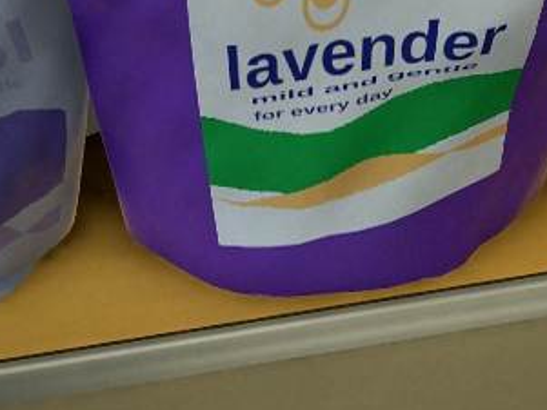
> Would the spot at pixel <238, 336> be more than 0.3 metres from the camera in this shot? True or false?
True.
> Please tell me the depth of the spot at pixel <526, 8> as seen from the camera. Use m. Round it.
About 0.66 metres.
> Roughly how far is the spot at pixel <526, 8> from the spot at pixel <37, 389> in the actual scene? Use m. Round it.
About 0.19 metres.
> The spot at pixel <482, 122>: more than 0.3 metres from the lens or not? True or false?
True.
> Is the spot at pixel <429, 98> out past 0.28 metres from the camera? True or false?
True.
